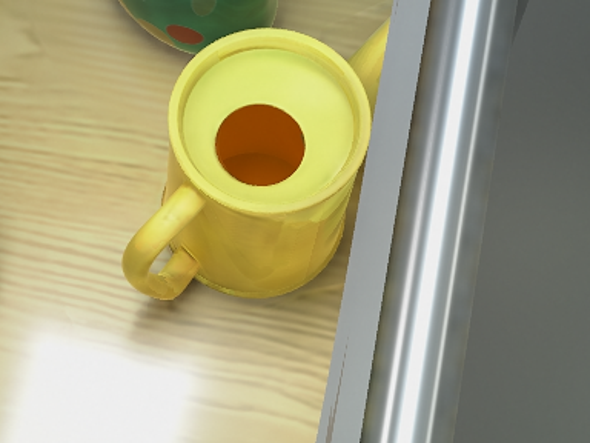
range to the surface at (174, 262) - 1.34 meters
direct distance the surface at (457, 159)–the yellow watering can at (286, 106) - 0.74 meters
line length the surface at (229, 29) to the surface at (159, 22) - 0.04 meters
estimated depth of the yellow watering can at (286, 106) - 1.27 meters
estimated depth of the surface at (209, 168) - 1.26 meters
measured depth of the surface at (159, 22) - 1.36 meters
